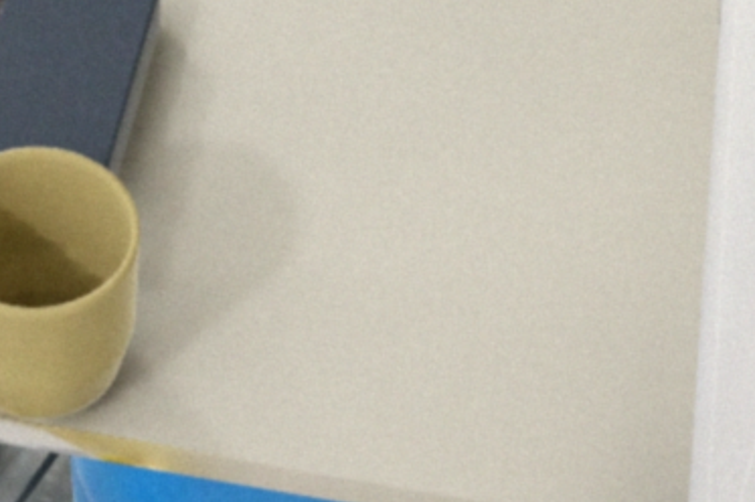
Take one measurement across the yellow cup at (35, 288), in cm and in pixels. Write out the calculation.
Physical size ≈ 10.7 cm
Edges: (35, 147), (35, 418)
Size in the image = 418 - 147 = 271 px
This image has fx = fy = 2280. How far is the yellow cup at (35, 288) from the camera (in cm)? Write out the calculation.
Distance = focal length * physical size / size in the image = 2280 * 10.7 / 271 = 90.0 cm
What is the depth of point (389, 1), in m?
1.107
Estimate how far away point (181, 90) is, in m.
1.063
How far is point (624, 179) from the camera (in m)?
1.015
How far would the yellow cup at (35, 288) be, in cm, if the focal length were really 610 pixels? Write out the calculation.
Distance = focal length * physical size / size in the image = 610 * 10.7 / 271 = 24.1 cm
